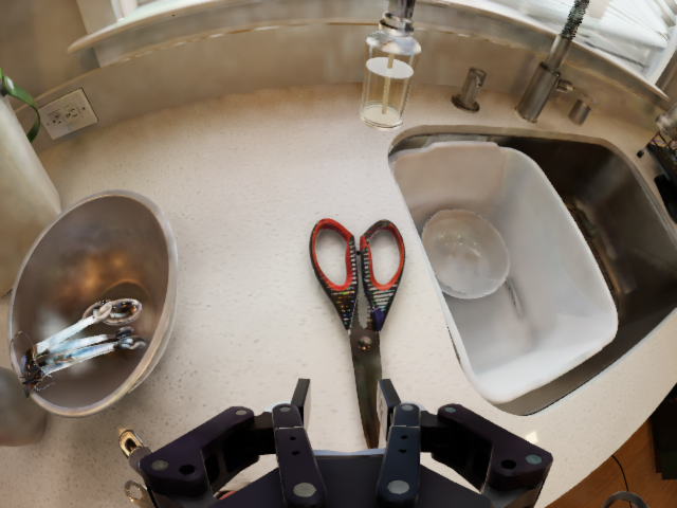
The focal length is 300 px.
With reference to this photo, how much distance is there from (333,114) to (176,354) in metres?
0.36

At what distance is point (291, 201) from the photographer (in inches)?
12.45

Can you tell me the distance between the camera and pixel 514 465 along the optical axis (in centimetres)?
6.9

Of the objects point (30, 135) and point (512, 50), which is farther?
point (512, 50)

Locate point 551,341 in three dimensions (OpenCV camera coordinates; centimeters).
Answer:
(37.9, 15.5, 42.9)

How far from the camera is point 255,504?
6.2 cm

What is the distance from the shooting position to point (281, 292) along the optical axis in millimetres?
267

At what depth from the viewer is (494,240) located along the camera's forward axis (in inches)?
19.98

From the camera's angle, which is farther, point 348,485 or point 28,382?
point 28,382

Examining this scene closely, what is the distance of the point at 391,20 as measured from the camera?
256 mm

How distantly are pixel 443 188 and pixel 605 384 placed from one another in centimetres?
39.5

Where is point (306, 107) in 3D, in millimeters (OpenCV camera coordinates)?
(-47, -213, 402)

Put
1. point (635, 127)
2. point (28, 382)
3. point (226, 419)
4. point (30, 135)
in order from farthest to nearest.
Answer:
point (635, 127)
point (30, 135)
point (28, 382)
point (226, 419)

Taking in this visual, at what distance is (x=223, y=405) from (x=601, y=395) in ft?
1.29

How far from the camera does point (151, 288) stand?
0.833 feet

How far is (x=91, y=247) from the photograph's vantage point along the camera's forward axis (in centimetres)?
24.0

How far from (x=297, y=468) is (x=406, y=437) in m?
0.04

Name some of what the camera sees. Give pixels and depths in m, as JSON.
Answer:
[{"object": "bowl", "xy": [469, 240], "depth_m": 0.544}, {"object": "scissors", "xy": [364, 346], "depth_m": 0.237}, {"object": "clear soap dispenser", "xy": [378, 111], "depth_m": 0.358}, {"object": "measuring spoons", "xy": [105, 308], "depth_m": 0.226}]
